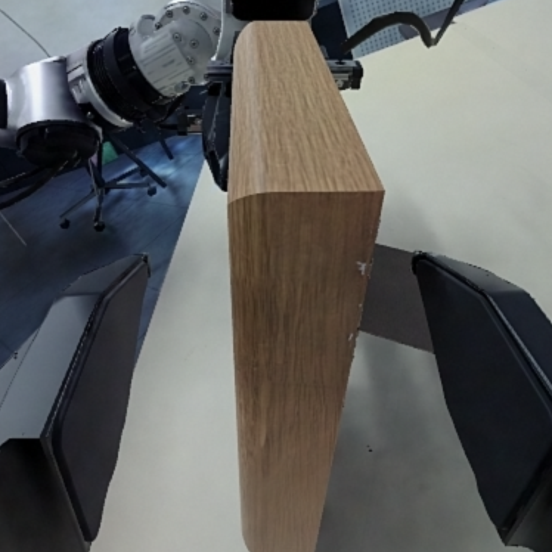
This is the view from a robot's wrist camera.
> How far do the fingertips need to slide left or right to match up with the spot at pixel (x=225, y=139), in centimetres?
1.7 centimetres left
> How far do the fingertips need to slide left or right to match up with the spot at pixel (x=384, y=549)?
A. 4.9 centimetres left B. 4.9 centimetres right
B. 4.9 centimetres right
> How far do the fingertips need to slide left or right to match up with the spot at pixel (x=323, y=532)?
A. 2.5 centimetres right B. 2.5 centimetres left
A. 2.5 centimetres right
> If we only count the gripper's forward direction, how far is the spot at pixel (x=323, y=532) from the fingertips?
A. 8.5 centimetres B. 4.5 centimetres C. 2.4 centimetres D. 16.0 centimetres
C. 2.4 centimetres
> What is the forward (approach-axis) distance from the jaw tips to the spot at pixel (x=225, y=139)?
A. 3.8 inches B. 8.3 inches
A. 3.8 inches
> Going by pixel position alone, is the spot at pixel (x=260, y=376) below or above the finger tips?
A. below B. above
A. below
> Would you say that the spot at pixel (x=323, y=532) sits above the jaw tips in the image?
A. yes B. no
B. no
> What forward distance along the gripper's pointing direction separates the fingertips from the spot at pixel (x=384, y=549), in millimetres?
12 millimetres
